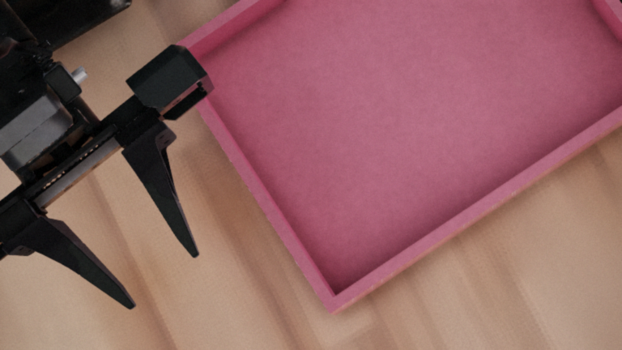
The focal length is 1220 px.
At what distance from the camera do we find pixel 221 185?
883 millimetres

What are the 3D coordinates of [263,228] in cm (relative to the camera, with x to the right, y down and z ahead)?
(-3.4, 3.8, 87.5)

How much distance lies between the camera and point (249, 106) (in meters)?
0.884

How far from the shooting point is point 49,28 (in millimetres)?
889

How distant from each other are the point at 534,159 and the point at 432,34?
0.115 metres

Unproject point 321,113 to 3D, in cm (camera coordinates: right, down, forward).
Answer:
(0.8, -4.4, 87.7)

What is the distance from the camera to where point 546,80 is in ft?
2.822

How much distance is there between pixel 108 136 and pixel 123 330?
22.1 centimetres

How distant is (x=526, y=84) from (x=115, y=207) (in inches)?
12.14

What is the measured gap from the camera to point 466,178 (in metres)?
0.857

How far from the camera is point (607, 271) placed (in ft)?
2.759

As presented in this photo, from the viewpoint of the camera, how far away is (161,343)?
2.862 feet

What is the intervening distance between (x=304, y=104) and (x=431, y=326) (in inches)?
7.12

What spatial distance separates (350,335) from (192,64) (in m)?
0.264

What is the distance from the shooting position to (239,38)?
2.928 feet

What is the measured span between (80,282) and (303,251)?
173 mm

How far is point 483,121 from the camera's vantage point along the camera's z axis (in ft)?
2.826

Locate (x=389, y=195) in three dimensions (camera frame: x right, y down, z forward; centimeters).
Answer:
(5.6, 1.5, 86.2)
